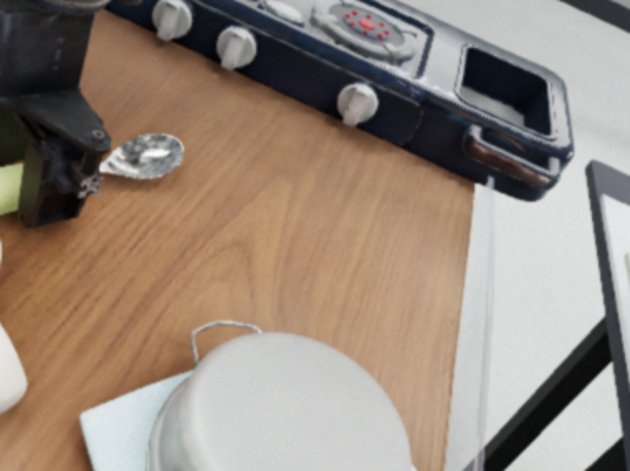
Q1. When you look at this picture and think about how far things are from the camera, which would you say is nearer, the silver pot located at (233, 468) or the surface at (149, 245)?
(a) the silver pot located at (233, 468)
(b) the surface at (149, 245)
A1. (a) the silver pot located at (233, 468)

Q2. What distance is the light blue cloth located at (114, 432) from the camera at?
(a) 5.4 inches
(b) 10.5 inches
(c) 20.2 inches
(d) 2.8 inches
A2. (b) 10.5 inches

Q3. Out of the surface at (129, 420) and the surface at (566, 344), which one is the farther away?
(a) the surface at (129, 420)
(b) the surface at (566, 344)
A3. (b) the surface at (566, 344)

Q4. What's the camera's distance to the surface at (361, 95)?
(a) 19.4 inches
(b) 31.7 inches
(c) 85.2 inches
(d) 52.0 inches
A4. (a) 19.4 inches

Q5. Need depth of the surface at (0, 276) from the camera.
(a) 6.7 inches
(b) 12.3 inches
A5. (b) 12.3 inches

